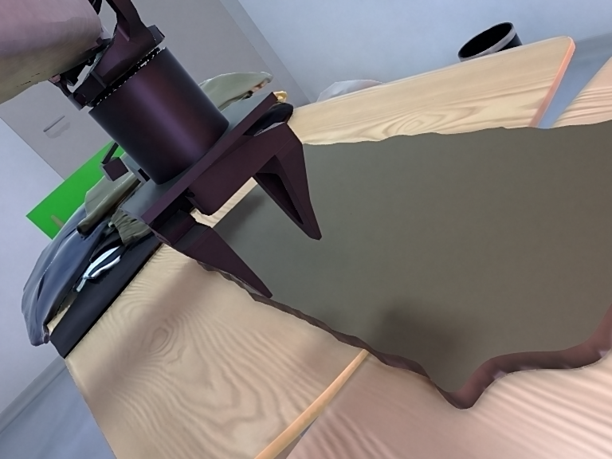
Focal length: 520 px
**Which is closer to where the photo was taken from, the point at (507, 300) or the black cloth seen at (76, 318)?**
the point at (507, 300)

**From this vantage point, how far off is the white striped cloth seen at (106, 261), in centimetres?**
about 91.6 centimetres

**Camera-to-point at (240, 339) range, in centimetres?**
about 48.7 centimetres

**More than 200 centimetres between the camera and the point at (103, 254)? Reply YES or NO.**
NO

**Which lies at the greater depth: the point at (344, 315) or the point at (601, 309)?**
the point at (344, 315)

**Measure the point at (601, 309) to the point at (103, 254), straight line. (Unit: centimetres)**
about 84.8 centimetres

